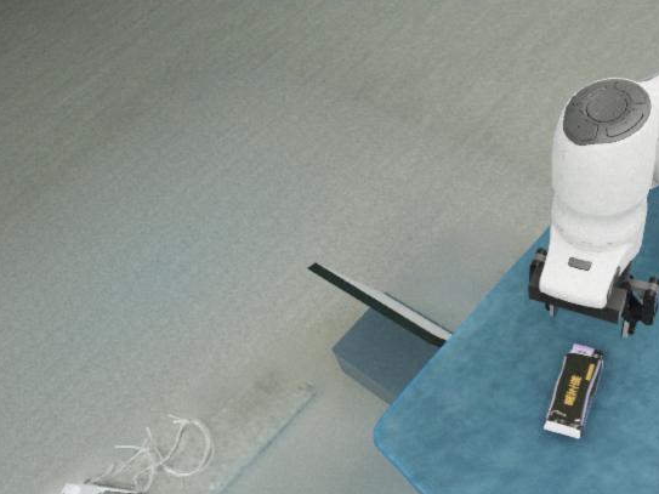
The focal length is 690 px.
- Give me the difference in range between the point at 547,236 and the black wrapped snack at pixel 585,362, the first being farther. (in m) A rough figure will do. Number only.
= 0.20
- Do you think the point at 516,316 or the point at 624,152 is closer to the camera?
= point at 624,152
- What's the depth to the point at 626,397 (m)? A rough figure will do. Number only.
= 0.92
- Camera distance of the point at 654,483 (m)? A rough figure will do. Number only.
= 0.84
- How far is the point at 458,368 from where the picture was taken (m)? A rough figure will do. Number only.
= 1.02
- From where this photo was taken, how far away is the point at 586,414 (m)? A rough figure will do. Number only.
= 0.89
